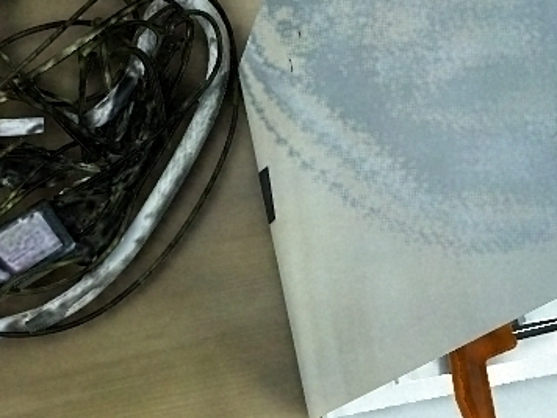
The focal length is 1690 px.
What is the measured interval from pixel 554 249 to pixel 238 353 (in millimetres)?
717

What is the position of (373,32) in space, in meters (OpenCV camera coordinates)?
(0.049, -0.092, 0.876)

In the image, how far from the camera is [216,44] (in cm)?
136.9

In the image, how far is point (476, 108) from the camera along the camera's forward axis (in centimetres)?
71.2

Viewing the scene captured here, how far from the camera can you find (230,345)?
1339mm

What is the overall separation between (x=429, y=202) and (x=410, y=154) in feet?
0.107

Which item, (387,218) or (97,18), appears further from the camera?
(97,18)

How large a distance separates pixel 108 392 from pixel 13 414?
0.075 m

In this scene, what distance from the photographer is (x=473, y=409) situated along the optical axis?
1.012m

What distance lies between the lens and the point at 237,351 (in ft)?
4.392

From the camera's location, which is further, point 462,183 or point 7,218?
point 7,218

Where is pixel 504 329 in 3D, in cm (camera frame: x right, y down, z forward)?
(13.7, 7.3, 102.8)

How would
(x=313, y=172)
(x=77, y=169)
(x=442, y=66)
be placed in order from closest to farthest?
(x=442, y=66)
(x=313, y=172)
(x=77, y=169)

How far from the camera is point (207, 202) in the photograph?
135.9cm

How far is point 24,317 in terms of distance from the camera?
1.309 metres

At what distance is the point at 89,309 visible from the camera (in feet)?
4.369

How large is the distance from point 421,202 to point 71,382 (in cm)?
55.1

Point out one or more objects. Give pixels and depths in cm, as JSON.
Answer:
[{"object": "power adapter", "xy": [24, 232], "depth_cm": 130.5}, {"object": "tangled black cables", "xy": [11, 163], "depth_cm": 133.1}]
